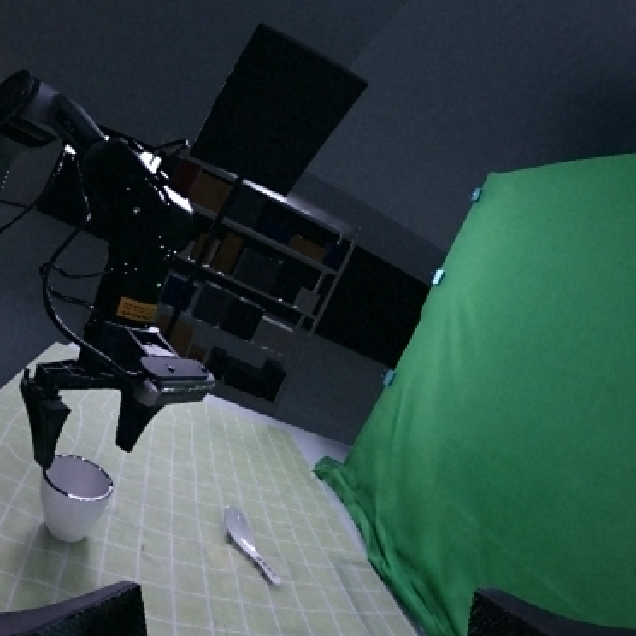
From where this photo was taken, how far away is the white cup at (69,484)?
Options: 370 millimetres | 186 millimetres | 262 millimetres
370 millimetres
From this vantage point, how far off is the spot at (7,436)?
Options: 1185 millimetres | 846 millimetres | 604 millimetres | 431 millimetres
431 millimetres
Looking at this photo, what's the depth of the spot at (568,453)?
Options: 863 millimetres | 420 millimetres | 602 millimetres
420 millimetres
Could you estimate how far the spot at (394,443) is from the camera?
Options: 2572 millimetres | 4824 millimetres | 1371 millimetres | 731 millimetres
731 millimetres
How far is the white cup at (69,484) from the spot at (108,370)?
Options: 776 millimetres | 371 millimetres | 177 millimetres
177 millimetres
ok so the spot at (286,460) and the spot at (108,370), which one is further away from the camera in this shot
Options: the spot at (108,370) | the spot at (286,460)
the spot at (286,460)
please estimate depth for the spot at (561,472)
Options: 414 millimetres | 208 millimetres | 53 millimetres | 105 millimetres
414 millimetres
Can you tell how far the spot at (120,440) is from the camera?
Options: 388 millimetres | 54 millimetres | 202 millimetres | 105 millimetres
388 millimetres
